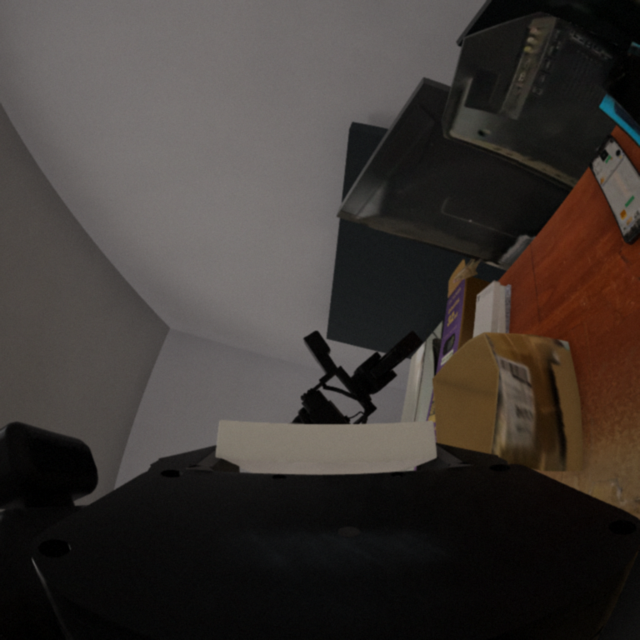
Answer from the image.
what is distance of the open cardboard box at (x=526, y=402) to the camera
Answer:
~266 millimeters
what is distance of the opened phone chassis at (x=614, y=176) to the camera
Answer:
~237 millimeters
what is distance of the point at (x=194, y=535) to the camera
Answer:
~32 millimeters
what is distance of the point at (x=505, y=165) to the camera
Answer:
~392 millimeters
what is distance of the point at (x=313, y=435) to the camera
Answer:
~110 millimeters
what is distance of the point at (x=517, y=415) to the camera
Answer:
~256 millimeters
